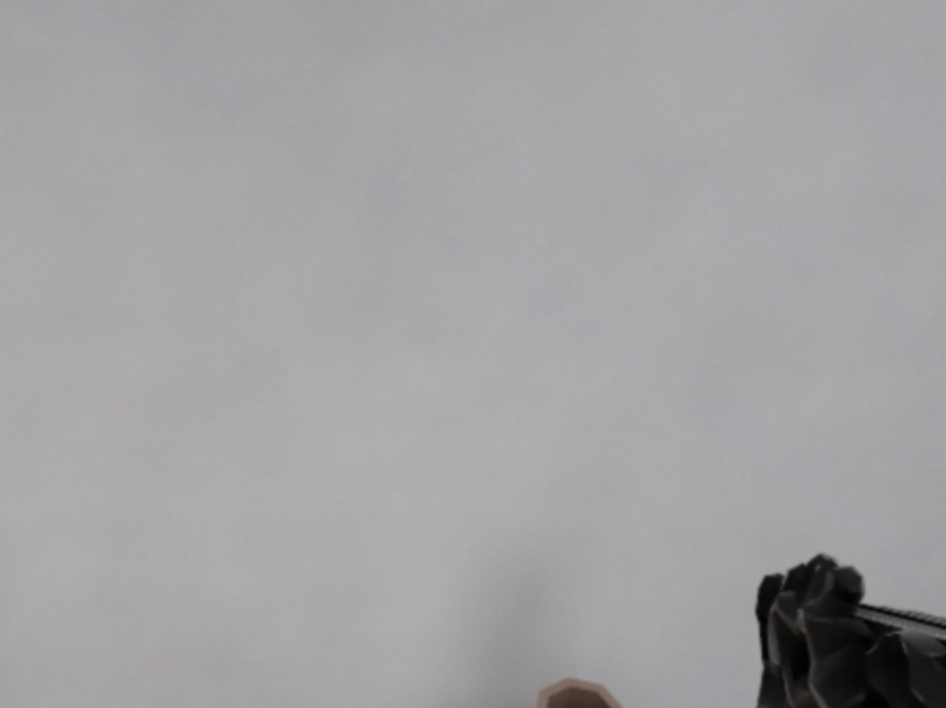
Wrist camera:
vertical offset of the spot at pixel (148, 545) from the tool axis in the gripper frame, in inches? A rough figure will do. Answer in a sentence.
The up/down offset of the spot at pixel (148, 545) from the tool axis, in the tool frame, is 2 inches down.
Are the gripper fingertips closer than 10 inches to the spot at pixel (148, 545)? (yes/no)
yes
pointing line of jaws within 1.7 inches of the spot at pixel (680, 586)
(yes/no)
no
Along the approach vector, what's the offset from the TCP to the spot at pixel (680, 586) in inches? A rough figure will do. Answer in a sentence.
The gripper's remaining advance to be level with the spot at pixel (680, 586) is 5 inches.
